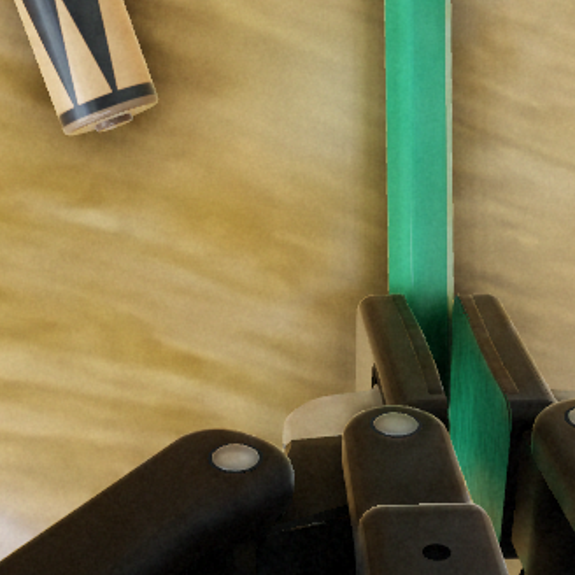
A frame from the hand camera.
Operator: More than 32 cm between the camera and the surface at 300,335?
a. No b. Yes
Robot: a
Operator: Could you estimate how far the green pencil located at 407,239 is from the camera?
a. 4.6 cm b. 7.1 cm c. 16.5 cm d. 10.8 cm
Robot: c
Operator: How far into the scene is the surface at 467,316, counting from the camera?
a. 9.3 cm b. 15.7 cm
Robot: b
